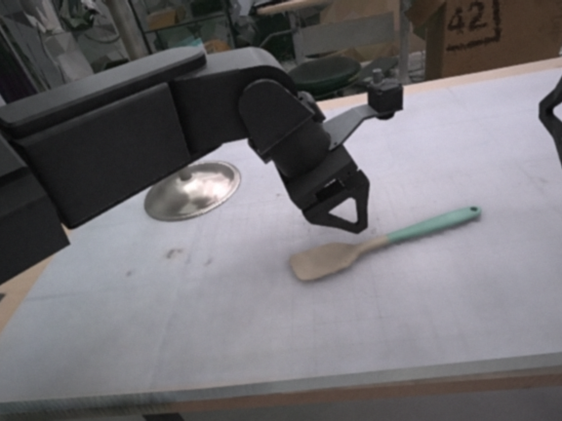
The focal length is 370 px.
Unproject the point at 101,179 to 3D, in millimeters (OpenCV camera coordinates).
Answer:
(-118, -20, 247)

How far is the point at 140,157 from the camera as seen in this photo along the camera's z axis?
10.33 inches

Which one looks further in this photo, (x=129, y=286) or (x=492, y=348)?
(x=129, y=286)

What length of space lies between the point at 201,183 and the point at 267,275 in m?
0.203

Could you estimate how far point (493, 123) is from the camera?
546mm

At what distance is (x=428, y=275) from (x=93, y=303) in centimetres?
35.7

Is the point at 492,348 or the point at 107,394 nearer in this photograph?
the point at 492,348

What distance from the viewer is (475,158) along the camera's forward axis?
0.488 metres

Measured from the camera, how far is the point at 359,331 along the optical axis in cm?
32.5

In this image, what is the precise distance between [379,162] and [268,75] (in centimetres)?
28.4

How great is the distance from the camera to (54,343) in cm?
38.2

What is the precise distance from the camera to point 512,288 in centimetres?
32.8

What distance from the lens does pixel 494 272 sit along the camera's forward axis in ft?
1.133

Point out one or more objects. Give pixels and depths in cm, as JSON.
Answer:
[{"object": "green handled beige spatula", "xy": [332, 255], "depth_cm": 39.2}, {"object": "steel utensil stand", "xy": [189, 202], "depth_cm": 51.9}]

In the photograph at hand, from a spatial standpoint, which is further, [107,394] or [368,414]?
[368,414]

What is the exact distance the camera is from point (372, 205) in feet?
1.491

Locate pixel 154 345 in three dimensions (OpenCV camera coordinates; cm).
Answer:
(-12.0, 12.9, 35.6)

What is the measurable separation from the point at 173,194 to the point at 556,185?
474mm
